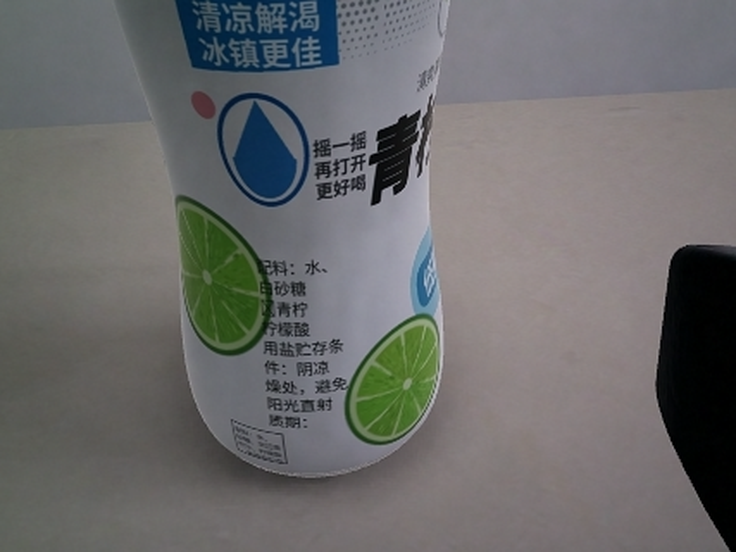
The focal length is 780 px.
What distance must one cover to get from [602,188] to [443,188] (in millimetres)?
63

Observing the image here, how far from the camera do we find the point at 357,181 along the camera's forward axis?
0.148m

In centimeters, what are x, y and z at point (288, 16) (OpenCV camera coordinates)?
(-1.3, -4.1, 12.3)

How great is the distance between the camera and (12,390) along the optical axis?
0.225m

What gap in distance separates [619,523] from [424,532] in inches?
1.84

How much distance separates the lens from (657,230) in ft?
0.928

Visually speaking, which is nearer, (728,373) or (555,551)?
(728,373)

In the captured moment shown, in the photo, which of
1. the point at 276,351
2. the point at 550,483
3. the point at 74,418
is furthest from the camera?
the point at 74,418

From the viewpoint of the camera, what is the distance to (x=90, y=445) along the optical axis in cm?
20.8

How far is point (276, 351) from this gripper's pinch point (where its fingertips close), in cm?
7.6

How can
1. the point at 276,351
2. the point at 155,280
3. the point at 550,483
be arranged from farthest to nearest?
the point at 155,280
the point at 550,483
the point at 276,351

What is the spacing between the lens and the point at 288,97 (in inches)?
5.22

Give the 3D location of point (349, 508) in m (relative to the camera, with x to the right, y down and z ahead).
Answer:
(-0.005, 0.057, 0.189)

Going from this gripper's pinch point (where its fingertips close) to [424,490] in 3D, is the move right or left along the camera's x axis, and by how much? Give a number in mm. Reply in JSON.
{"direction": "right", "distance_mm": 27}

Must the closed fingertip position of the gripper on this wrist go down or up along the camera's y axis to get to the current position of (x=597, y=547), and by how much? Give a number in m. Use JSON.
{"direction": "down", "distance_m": 0.058}

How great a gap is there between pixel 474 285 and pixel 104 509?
132mm

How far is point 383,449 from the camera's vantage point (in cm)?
19.1

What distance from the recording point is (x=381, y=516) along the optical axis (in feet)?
0.614

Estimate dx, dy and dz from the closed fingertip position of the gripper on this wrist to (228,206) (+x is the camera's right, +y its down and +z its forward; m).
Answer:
(-0.014, -0.019, 0.057)

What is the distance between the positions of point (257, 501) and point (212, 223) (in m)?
0.075

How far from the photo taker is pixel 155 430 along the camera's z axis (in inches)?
8.32

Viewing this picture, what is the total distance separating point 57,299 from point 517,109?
223 mm

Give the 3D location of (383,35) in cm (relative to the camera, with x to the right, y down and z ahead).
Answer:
(0.3, -4.1, 13.1)

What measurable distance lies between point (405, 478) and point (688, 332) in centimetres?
12.3

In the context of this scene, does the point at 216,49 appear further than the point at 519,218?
No

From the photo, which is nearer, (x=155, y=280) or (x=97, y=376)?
(x=97, y=376)

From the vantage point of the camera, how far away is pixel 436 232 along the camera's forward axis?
0.936ft
